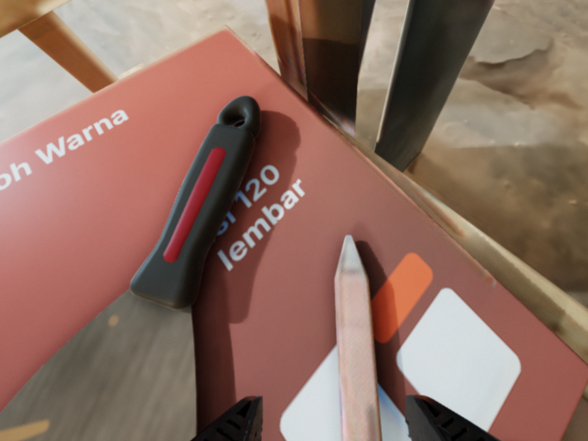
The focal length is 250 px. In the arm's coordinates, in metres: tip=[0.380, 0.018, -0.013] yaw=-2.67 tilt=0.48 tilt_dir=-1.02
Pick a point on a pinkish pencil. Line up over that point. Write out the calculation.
Pinkish pencil: at (362, 426)
Going straight down, the gripper lands at: (325, 356)
Offset right in the picture ≈ 0.014 m
Offset up in the picture ≈ -0.023 m
Picture right, in the arm's axes = (cos(yaw), sin(yaw)) = (cos(-2.67), sin(-2.67)) = (-0.891, -0.454)
Picture up, in the arm's axes = (-sin(yaw), cos(yaw)) = (0.454, -0.891)
Move = offset right × picture right + offset up × picture up = 0.014 × (-0.891, -0.454) + (-0.023) × (0.454, -0.891) = (-0.023, 0.014) m
Target = tip + move = (0.380, 0.018) + (-0.023, 0.014) = (0.357, 0.032) m
Distance to move = √((-0.023)² + 0.014²) = 0.027 m
Lined up to begin with (within 0.02 m)? 0.027 ≥ 0.02, so no
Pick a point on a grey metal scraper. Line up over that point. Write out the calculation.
Grey metal scraper: at (140, 342)
Going straight down, the gripper lands at: (325, 356)
Offset right in the picture ≈ -0.084 m
Offset up in the picture ≈ 0.006 m
Picture right, in the arm's axes = (cos(yaw), sin(yaw)) = (cos(-2.67), sin(-2.67)) = (-0.891, -0.454)
Picture up, in the arm's axes = (-sin(yaw), cos(yaw)) = (0.454, -0.891)
Move = offset right × picture right + offset up × picture up = -0.084 × (-0.891, -0.454) + 0.006 × (0.454, -0.891) = (0.078, 0.033) m
Target = tip + move = (0.380, 0.018) + (0.078, 0.033) = (0.458, 0.051) m
Distance to move = √(0.078² + 0.033²) = 0.085 m
Lined up to begin with (within 0.02 m)? 0.085 ≥ 0.02, so no
